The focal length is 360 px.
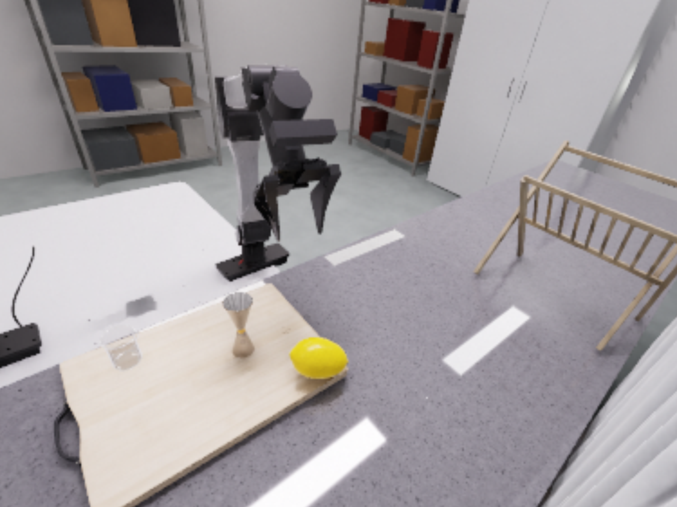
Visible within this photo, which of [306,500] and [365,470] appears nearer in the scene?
[306,500]

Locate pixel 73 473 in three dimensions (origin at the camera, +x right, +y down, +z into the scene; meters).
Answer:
(-0.344, 0.288, 0.478)

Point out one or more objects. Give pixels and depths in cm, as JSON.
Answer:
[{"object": "yellow lemon", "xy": [324, 363], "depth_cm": 56.3}, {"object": "silver metal jigger", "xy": [242, 347], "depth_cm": 61.5}, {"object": "light wooden cutting board", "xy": [192, 387], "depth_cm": 57.1}, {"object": "clear glass beaker", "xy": [123, 341], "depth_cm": 60.3}, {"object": "wooden rack", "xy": [598, 210], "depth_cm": 65.4}]

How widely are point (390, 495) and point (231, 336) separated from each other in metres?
0.366

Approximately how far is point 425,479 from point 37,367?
75.2cm

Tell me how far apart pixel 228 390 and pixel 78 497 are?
209 millimetres

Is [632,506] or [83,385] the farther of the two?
[83,385]

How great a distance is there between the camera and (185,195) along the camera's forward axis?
1352 millimetres

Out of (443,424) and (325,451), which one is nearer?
(325,451)

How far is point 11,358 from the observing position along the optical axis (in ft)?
2.372

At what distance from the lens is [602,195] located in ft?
4.616

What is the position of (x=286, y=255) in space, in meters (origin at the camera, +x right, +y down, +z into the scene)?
(-0.149, 0.007, 1.057)

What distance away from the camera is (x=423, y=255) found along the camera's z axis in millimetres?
960

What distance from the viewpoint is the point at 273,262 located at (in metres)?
1.043

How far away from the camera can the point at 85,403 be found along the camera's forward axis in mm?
539

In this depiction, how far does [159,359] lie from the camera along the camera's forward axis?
0.609 m

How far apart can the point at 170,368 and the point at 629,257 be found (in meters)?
1.228

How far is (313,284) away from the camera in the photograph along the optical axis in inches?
32.60
